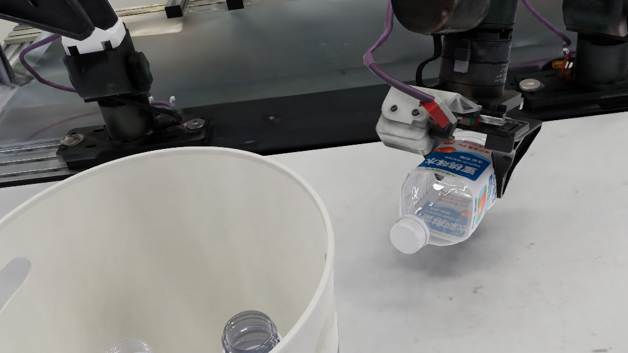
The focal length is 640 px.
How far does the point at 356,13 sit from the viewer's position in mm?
1142

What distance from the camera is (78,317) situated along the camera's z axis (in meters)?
0.40

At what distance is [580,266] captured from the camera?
0.60 metres

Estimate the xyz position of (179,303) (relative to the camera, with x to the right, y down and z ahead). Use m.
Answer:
(-0.093, 0.089, 0.447)

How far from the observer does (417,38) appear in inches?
40.52

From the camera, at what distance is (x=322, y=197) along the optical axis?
2.408 ft

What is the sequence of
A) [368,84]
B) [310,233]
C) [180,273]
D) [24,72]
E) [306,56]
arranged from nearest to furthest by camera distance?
[310,233], [180,273], [368,84], [306,56], [24,72]

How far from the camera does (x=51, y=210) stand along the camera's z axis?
0.37m

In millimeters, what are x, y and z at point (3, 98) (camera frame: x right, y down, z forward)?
(-508, -127, 1050)

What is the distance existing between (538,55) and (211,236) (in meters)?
0.68

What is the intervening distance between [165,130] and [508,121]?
48.5cm

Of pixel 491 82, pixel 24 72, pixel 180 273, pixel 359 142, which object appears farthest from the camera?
pixel 24 72

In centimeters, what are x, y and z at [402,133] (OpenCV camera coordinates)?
(6.7, -3.3, 48.6)

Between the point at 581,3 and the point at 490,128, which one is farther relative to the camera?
the point at 581,3

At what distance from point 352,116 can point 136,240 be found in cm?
49.6

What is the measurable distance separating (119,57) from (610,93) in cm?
59.7

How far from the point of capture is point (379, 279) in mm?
618

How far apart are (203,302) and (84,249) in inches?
3.75

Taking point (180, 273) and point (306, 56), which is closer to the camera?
point (180, 273)

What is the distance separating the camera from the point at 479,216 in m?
0.57

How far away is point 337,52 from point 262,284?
25.96 inches

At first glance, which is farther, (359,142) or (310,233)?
(359,142)

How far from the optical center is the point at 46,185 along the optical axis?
0.83 meters
